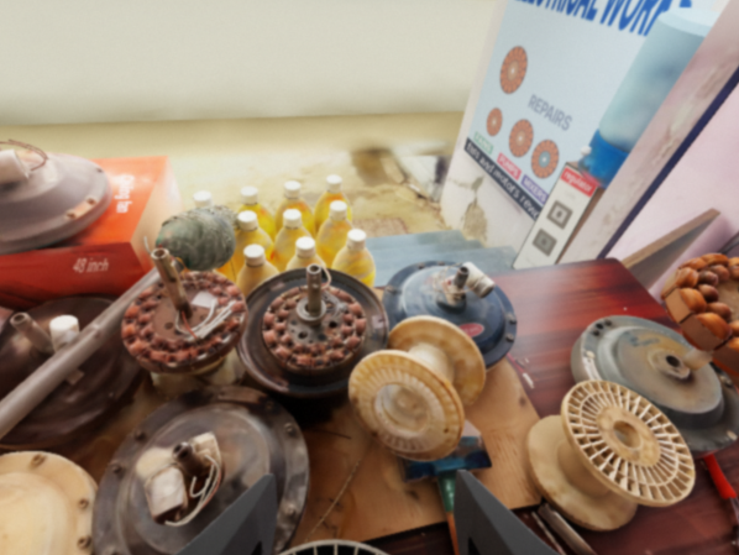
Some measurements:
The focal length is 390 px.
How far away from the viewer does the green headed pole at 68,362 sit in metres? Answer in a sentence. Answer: I'd estimate 0.385 m.
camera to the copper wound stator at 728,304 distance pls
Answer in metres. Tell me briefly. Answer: Roughly 0.314 m.
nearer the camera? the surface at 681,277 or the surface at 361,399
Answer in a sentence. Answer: The surface at 681,277 is closest.
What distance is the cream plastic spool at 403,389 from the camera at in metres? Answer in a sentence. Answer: It's about 0.411 m away.
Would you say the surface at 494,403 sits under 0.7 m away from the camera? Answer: yes
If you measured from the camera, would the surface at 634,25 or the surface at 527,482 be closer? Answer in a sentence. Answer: It's the surface at 527,482.
